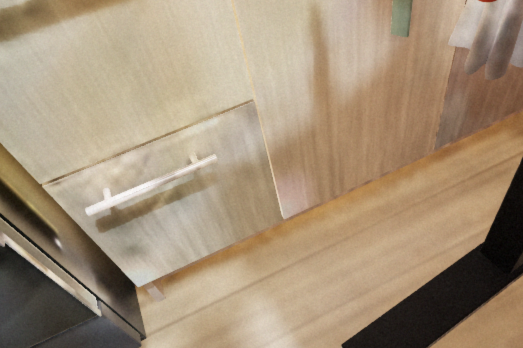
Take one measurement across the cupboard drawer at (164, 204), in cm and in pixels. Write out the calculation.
True span ≈ 30.0 cm
Opposite edges: (89, 235), (269, 163)
Span in the image = √((269 - 89)² + (235 - 163)²) = 194 px
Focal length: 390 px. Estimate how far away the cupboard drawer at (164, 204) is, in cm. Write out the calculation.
Distance = focal length · true span / span in the image = 390 · 30.0 / 194 = 60.3 cm
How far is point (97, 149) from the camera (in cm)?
50.3
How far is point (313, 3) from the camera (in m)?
0.493
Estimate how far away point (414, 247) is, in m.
0.827
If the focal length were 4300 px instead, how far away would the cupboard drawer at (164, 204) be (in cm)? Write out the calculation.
Distance = focal length · true span / span in the image = 4300 · 30.0 / 194 = 664.9 cm
